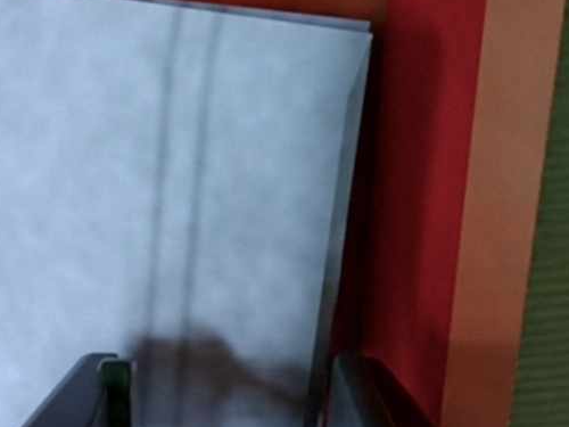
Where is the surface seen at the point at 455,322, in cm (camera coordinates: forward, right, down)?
(9.4, 1.8, 1.2)

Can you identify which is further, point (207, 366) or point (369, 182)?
point (369, 182)

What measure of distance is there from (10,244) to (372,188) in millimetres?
52

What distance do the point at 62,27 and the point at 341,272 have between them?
58 millimetres

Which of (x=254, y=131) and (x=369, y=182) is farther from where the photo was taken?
(x=369, y=182)

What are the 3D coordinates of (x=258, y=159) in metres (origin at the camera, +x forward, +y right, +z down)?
(0.087, -0.003, -0.005)

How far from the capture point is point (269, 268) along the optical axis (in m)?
0.090

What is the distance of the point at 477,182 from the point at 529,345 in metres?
0.062

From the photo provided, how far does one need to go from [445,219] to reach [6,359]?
0.052m

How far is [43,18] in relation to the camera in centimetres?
8.9

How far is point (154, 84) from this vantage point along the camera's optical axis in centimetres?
8.7

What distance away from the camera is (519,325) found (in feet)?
0.312

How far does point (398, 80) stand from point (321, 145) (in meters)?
0.031

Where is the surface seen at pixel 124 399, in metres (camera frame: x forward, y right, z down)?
(0.082, -0.015, 0.017)

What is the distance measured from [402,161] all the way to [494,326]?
0.026 m

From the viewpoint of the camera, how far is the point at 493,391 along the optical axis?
0.097 meters

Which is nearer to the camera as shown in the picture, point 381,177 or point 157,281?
point 157,281

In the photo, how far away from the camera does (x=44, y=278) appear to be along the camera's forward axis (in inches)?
3.80

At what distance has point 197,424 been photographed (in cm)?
9.7

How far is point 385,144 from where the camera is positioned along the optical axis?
0.119m

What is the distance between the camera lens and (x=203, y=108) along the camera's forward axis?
0.284 feet
